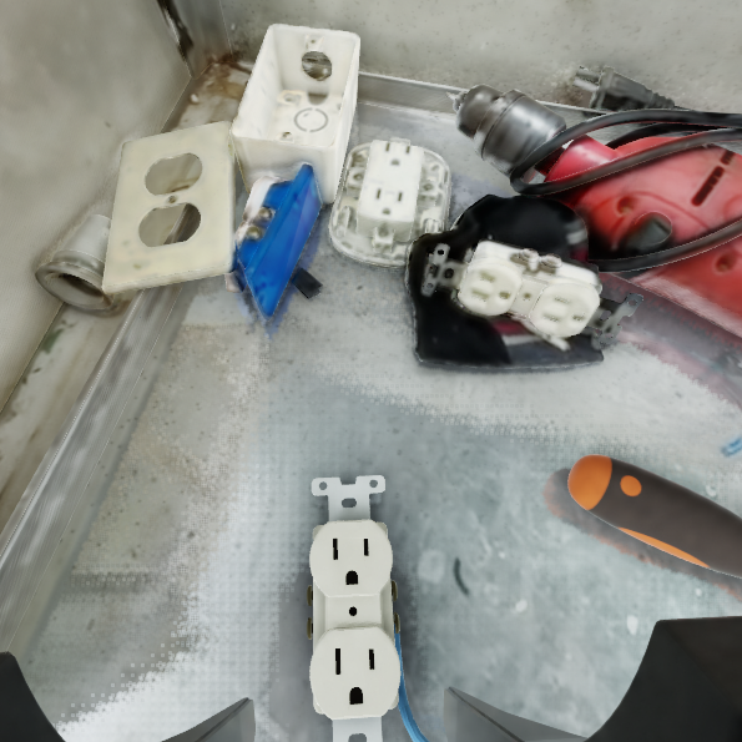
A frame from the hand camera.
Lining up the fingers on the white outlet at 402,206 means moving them 3.5 cm right and 14.3 cm up.
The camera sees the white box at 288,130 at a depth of 33.1 cm.
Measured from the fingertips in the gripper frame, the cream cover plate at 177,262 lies 8.6 cm left, 11.3 cm up and 15.1 cm forward.
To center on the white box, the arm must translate left.
